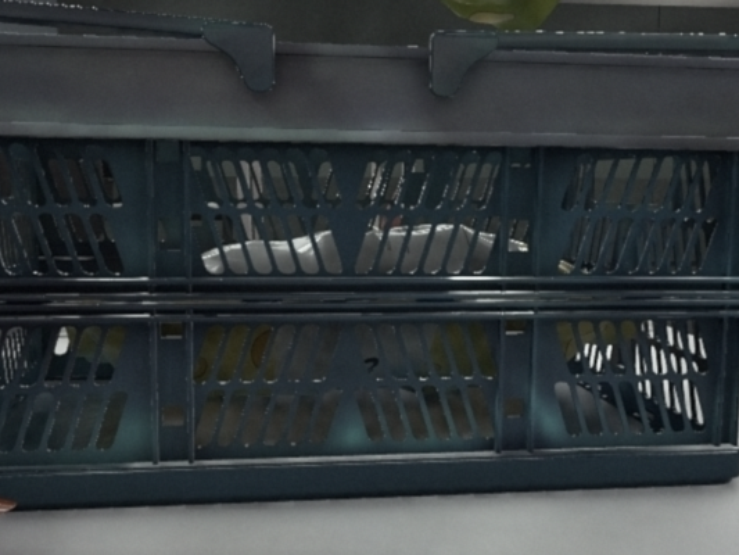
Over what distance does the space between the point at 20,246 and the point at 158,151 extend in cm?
18.9

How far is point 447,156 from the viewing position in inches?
19.78

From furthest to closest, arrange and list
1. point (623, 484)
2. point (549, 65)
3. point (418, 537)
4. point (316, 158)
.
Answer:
point (316, 158), point (623, 484), point (549, 65), point (418, 537)

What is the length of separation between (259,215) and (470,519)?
124mm

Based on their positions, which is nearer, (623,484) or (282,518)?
(282,518)

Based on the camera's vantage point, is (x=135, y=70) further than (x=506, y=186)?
No

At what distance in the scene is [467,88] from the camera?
309mm

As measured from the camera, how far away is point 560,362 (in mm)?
331

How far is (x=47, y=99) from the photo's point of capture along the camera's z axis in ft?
0.949

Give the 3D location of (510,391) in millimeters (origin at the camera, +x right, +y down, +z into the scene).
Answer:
(51, 41, 329)

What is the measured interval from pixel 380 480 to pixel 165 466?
7.4 cm

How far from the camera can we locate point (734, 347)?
340 mm

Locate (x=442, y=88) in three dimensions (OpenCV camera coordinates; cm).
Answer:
(2.4, -6.3, 30.4)

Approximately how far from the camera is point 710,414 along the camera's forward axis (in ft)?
1.120

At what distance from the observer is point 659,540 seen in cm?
28.7

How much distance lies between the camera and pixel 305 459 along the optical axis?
12.51 inches

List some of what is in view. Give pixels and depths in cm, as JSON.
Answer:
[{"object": "dark teal crate", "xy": [85, 428], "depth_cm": 39.2}]

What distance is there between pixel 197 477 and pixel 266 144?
11.5 centimetres
